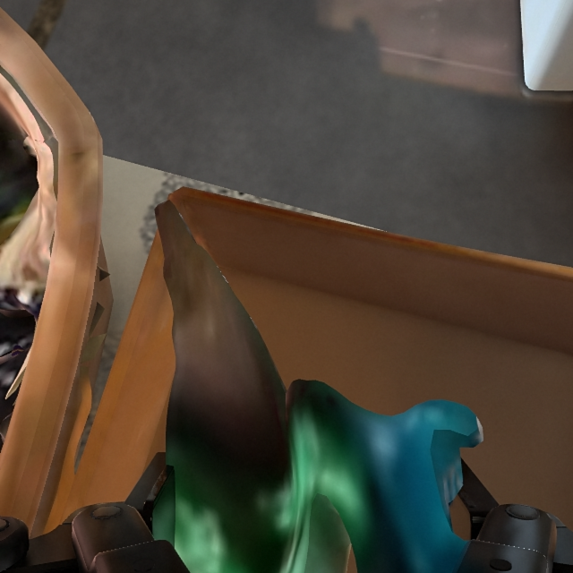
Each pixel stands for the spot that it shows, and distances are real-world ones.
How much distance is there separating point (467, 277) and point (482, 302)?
2.3 cm

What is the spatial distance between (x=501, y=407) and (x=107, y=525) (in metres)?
0.223

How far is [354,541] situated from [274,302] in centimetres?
20.5

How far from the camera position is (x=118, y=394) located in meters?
0.238

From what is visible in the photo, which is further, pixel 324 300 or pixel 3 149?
pixel 324 300

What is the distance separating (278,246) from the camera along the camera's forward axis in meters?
0.283

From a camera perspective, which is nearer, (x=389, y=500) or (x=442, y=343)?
(x=389, y=500)

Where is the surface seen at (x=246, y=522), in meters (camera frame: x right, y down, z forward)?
(-0.009, 0.054, 0.148)

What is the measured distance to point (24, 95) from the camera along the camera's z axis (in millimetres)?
225

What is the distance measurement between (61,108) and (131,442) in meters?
0.138

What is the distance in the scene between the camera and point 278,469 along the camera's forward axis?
0.488ft

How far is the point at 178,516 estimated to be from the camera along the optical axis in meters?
0.146

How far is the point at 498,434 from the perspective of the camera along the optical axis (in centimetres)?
28.9

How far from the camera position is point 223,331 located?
0.147m

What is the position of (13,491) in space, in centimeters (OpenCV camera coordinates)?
(-7.2, 5.4, 17.1)

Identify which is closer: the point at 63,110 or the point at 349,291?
the point at 63,110

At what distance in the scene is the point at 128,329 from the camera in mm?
245
